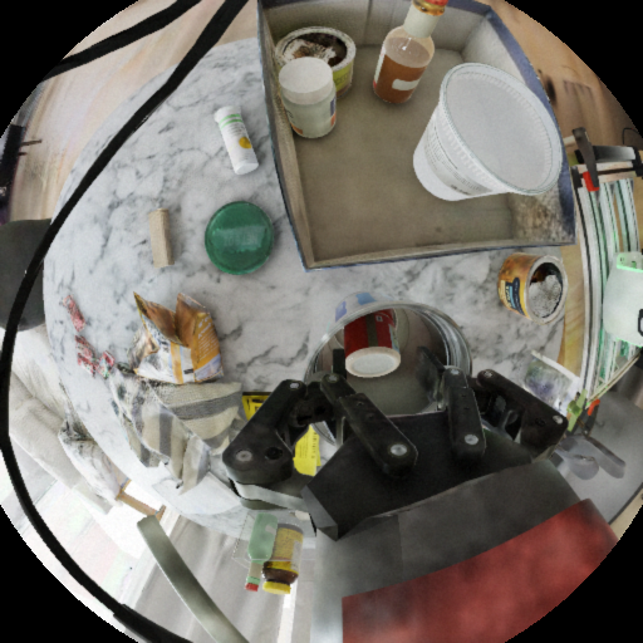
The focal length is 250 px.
The z-distance from the camera to the orange label open can at (518, 275) is 23.4 cm.
The distance between the lens and the translucent plastic tub at (499, 137) is 16.9 cm.
The distance from the camera to pixel (133, 328) is 32.0 cm.
By my estimate, the crumpled orange bag at (145, 359) is 25.9 cm from the camera.
For pixel (509, 399) versus the cloth at (191, 418), the deeper object is the cloth at (191, 418).
In the real scene, the cloth at (191, 418) and pixel (264, 235) are separated by 24.0 cm, point to point.
The depth of the green round lid at (246, 235) is 27.2 cm.
